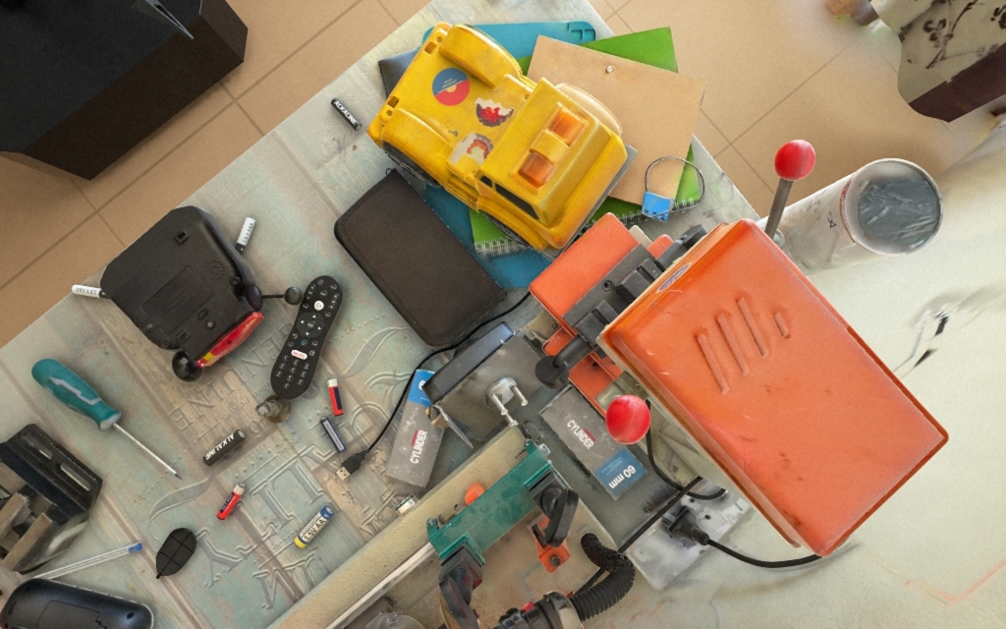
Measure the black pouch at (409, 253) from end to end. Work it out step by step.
Physical size ≈ 19.1 cm
Edge pixels: (359, 197), (473, 326)
Apparent size = √((473 - 359)² + (326 - 197)²) = 172 px
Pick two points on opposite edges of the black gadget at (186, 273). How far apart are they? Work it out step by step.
Physical size ≈ 15.9 cm
Edge pixels: (148, 229), (245, 339)
Apparent size = √((245 - 148)² + (339 - 229)²) = 147 px
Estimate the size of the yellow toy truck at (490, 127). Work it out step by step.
Physical size ≈ 24.6 cm
Edge pixels: (404, 72), (604, 200)
Apparent size = √((604 - 404)² + (200 - 72)²) = 237 px
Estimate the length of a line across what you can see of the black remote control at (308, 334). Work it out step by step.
Physical size ≈ 14.6 cm
Edge pixels: (282, 398), (333, 277)
Apparent size = √((333 - 282)² + (398 - 277)²) = 131 px
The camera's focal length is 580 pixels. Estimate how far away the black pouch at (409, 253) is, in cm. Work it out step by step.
Depth = focal length · physical size / apparent size = 580 · 19.1 / 172 = 64.4 cm
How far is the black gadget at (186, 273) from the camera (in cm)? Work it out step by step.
Depth = focal length · physical size / apparent size = 580 · 15.9 / 147 = 62.7 cm
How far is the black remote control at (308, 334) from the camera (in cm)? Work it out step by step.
Depth = focal length · physical size / apparent size = 580 · 14.6 / 131 = 64.6 cm
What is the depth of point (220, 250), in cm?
63.0
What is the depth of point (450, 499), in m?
0.607
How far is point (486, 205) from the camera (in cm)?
58.7
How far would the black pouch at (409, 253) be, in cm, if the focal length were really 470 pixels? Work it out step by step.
Depth = focal length · physical size / apparent size = 470 · 19.1 / 172 = 52.2 cm
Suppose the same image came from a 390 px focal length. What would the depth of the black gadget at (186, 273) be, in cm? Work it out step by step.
Depth = focal length · physical size / apparent size = 390 · 15.9 / 147 = 42.2 cm
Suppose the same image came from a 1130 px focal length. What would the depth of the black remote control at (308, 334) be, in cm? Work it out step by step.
Depth = focal length · physical size / apparent size = 1130 · 14.6 / 131 = 125.9 cm
